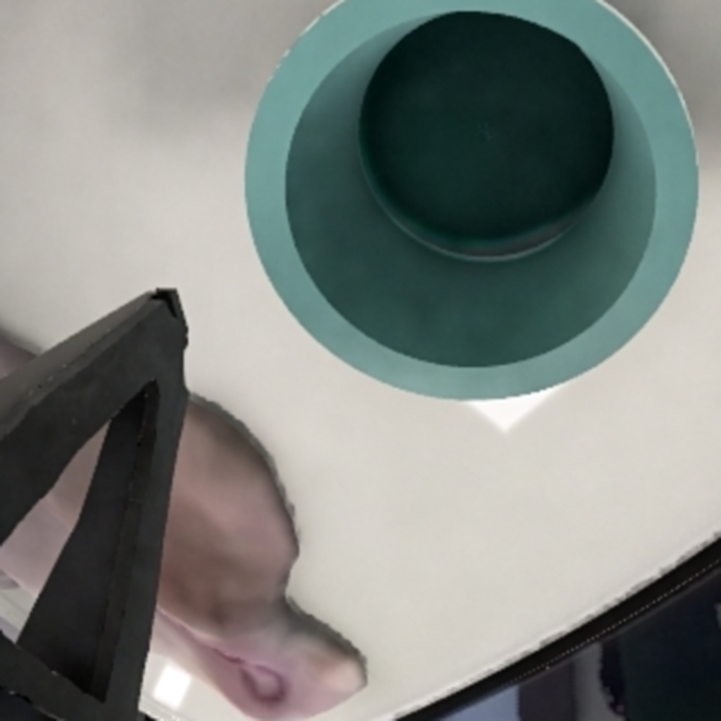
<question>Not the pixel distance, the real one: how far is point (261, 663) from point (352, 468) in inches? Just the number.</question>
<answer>3.3</answer>
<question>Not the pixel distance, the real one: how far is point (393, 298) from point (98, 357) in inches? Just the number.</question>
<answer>2.1</answer>
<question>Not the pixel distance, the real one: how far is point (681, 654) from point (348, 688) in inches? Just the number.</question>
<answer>4.6</answer>
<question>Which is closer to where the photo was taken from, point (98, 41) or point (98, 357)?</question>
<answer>point (98, 357)</answer>
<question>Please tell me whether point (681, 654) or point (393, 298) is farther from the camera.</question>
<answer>point (681, 654)</answer>
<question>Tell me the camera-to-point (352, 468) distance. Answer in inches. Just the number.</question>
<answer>7.4</answer>
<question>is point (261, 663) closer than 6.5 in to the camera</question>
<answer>nope</answer>
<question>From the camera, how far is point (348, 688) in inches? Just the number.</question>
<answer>9.2</answer>
